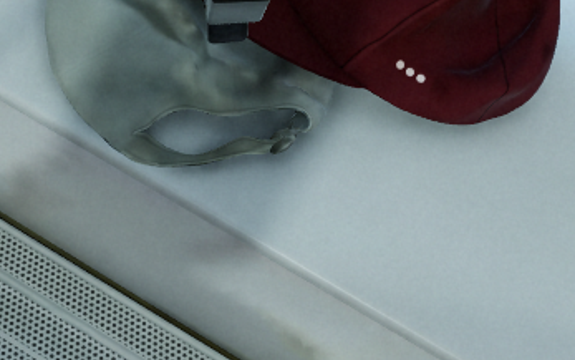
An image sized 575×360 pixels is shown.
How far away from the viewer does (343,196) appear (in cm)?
65.1

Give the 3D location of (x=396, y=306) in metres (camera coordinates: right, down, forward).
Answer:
(0.065, 0.074, 0.618)

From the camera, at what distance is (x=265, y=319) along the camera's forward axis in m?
0.713

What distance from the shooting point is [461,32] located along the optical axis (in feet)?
2.312

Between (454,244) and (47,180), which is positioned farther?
(47,180)

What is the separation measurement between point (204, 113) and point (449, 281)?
18.6cm

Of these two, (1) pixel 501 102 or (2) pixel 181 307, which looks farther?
(2) pixel 181 307

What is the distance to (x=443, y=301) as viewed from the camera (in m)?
0.628

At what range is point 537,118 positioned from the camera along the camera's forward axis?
729 mm

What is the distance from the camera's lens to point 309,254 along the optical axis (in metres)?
0.621

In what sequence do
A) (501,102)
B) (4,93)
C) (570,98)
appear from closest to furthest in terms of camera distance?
(4,93) → (501,102) → (570,98)

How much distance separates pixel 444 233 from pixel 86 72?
24.7 centimetres

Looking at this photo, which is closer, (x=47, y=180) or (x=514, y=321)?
(x=514, y=321)

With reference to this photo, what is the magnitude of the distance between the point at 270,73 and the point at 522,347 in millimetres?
228

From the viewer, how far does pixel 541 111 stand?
734 mm

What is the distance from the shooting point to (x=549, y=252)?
0.667m

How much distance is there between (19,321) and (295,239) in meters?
0.235

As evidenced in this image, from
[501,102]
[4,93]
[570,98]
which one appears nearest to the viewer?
[4,93]

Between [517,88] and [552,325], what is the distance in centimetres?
15.8

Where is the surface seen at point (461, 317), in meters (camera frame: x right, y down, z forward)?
(0.103, 0.082, 0.625)

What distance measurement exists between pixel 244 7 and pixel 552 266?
30.0 centimetres

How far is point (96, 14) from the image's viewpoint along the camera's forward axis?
0.632 meters

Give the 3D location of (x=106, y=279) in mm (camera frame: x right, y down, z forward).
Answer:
(-136, 75, 769)
